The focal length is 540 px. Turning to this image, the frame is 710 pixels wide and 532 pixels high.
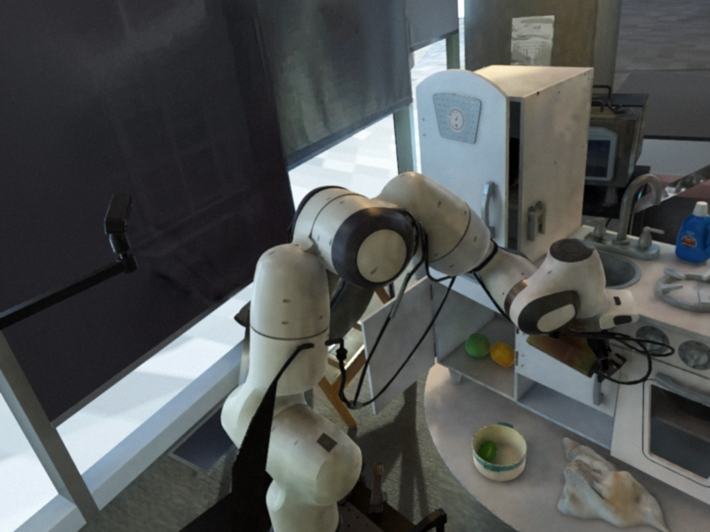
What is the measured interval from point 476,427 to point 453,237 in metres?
0.817

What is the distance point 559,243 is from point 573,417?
57.9cm

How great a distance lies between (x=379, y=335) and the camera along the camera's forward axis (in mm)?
791

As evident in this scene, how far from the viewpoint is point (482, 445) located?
4.323ft

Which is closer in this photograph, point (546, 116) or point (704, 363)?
point (704, 363)

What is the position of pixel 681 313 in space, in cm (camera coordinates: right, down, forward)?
(60.1, 8.7, 99.5)

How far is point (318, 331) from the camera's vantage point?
0.722m

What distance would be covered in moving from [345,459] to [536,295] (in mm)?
415

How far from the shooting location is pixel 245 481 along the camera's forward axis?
69.4 cm

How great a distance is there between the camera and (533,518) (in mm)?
1165

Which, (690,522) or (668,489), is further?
(668,489)

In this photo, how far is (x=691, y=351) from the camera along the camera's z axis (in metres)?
0.959

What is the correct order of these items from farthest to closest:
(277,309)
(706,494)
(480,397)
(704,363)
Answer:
(480,397)
(706,494)
(704,363)
(277,309)

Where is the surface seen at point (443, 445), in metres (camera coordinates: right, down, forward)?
(0.223, 0.455, 1.370)

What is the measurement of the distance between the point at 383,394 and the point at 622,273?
637 millimetres

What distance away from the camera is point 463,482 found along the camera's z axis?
49.87 inches

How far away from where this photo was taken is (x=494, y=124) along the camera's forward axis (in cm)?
103.0
